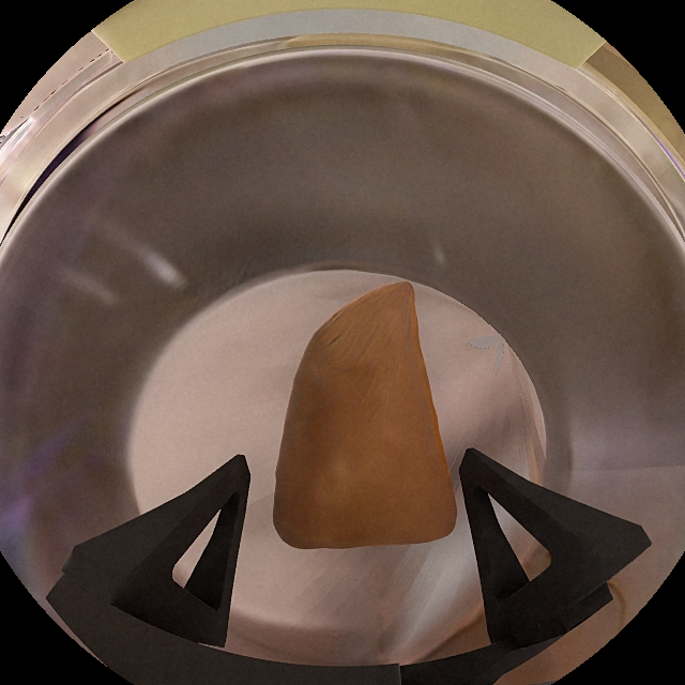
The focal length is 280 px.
Input: Can you tell me whether the brown wedge located at (378,385) or the point at (507,395) is closer to the camera?
A. the point at (507,395)
B. the brown wedge located at (378,385)
Output: B.
Input: The point at (228,279) — depth?
A. 3.5 cm
B. 12.0 cm
C. 6.5 cm
Output: B.
Input: What's the distance from my viewpoint to the point at (294,352)?
A. 5.9 cm
B. 11.9 cm
Output: B.
Input: For this image, determine the depth of the point at (519,268).
A. 10.0 cm
B. 20.0 cm
C. 14.1 cm
D. 28.2 cm
Output: A.
Input: For this image, is the point at (563,379) less than 20 cm away from the camera?
A. Yes
B. No
Output: A.
